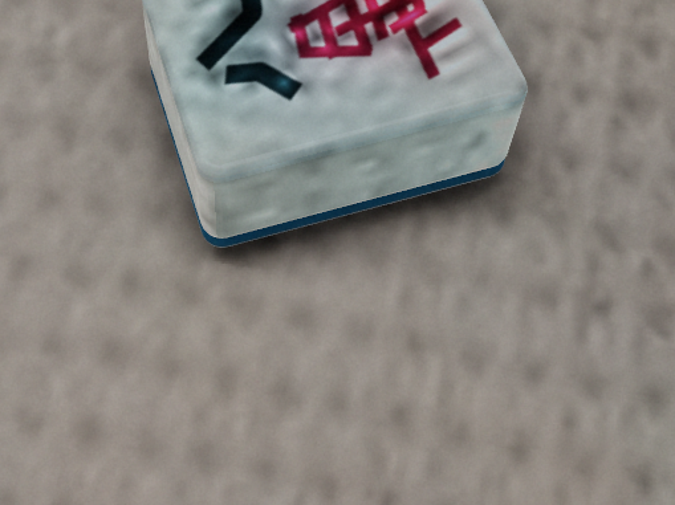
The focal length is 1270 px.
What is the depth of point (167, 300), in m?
0.176
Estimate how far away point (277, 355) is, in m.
0.172
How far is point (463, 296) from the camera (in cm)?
17.5
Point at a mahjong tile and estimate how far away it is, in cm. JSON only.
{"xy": [295, 77], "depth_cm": 16.3}
